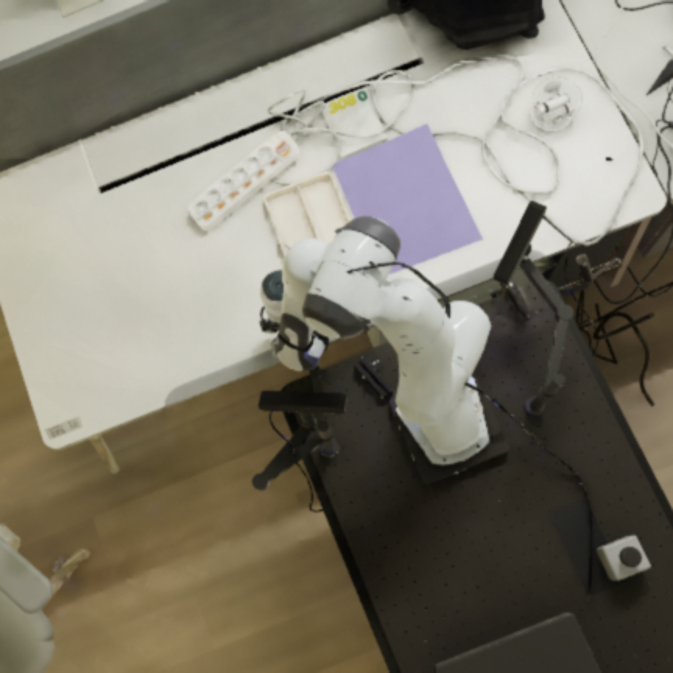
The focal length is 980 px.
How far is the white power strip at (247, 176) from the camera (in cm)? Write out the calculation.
Real size ≈ 34.1 cm
Edges: (194, 220), (300, 134)
Apparent size = √((300 − 194)² + (220 − 134)²) = 136 px
Depth = focal length × real size ÷ apparent size = 980 × 34.1 ÷ 136 = 245.7 cm
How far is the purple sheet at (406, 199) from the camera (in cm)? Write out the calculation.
Real size ≈ 32.2 cm
Edges: (382, 143), (431, 258)
Apparent size = √((431 − 382)² + (258 − 143)²) = 125 px
Depth = focal length × real size ÷ apparent size = 980 × 32.2 ÷ 125 = 252.4 cm
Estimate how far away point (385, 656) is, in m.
2.125
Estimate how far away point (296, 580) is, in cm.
290.6
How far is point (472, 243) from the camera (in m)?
2.347
